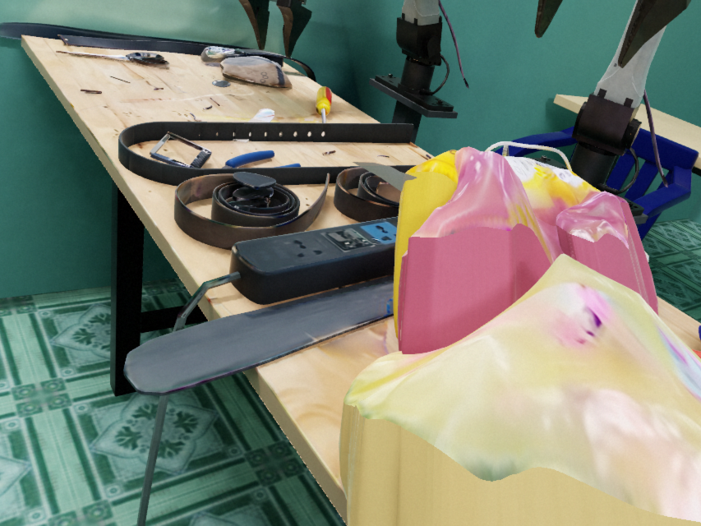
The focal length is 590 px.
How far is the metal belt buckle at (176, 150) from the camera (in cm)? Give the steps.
Actual size ≈ 6.0 cm
Edges: (157, 143), (205, 163)
Size in pixels = √((205 − 157)² + (163 − 143)²) = 52 px
Depth = focal length × actual size ÷ size in pixels = 590 × 6.0 ÷ 52 = 68.1 cm
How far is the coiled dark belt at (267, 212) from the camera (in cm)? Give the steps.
Actual size ≈ 14.7 cm
Edges: (174, 212), (320, 212)
Size in pixels = 320 − 174 = 146 px
Depth = focal length × actual size ÷ size in pixels = 590 × 14.7 ÷ 146 = 59.4 cm
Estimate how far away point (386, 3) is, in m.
1.366
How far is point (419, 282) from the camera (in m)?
0.427
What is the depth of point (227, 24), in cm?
118.5
